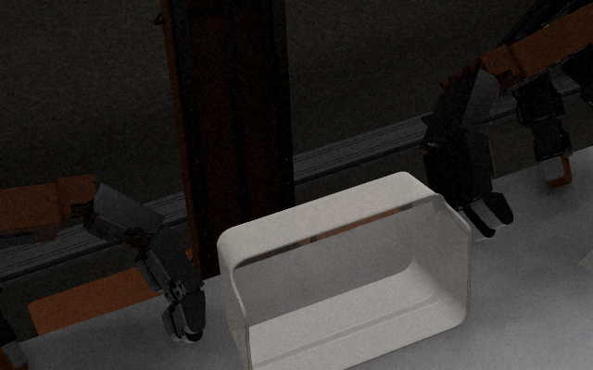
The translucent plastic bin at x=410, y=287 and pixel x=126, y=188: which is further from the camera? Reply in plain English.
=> For the translucent plastic bin at x=410, y=287 versus pixel x=126, y=188, the deeper object is pixel x=126, y=188.
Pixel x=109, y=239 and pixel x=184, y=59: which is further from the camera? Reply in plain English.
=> For pixel x=109, y=239 versus pixel x=184, y=59, the deeper object is pixel x=184, y=59.
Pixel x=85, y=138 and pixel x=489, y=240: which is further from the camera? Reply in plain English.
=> For pixel x=85, y=138 versus pixel x=489, y=240, the deeper object is pixel x=85, y=138.
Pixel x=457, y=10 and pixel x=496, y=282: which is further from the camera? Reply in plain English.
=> For pixel x=457, y=10 versus pixel x=496, y=282, the deeper object is pixel x=457, y=10.
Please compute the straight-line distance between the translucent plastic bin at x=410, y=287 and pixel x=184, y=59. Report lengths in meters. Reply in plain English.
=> Between the translucent plastic bin at x=410, y=287 and pixel x=184, y=59, the distance is 0.38m.
